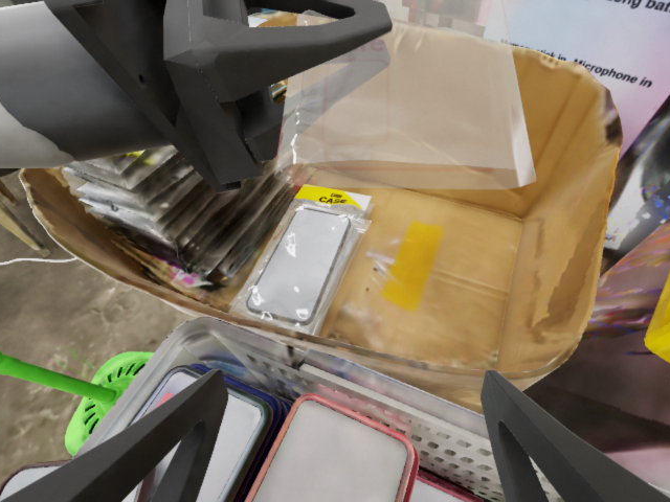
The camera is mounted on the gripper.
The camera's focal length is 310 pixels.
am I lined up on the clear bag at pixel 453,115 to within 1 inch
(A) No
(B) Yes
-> A
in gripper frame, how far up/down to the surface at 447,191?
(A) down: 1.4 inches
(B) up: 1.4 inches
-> A
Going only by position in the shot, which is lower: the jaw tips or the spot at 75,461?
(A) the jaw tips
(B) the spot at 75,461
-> B
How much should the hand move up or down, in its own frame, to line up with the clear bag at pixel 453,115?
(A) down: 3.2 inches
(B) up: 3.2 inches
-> B
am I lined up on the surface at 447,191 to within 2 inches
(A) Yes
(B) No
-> B
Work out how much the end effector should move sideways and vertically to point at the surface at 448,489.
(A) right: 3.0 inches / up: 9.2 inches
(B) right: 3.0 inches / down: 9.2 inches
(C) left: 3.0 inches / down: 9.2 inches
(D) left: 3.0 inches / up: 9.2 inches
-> B
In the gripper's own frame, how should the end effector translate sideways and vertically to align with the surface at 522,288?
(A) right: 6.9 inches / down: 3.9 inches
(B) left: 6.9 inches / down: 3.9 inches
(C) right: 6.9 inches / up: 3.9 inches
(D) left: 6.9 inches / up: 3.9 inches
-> A
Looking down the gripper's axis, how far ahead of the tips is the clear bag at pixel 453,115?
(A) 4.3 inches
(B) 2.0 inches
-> B
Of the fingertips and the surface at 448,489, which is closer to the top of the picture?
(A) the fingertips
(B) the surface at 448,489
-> A
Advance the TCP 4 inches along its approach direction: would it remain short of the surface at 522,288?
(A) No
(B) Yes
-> B
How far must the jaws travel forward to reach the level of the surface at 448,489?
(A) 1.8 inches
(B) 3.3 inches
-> B
